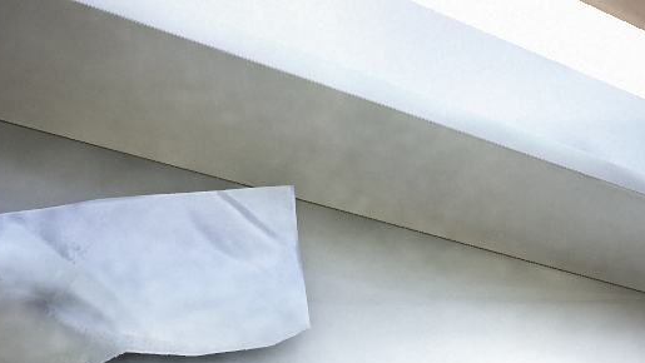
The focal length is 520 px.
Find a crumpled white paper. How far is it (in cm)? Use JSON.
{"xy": [24, 322], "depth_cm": 24.1}
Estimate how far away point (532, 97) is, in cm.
33.2
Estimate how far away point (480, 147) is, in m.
0.297
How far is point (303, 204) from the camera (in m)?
0.354
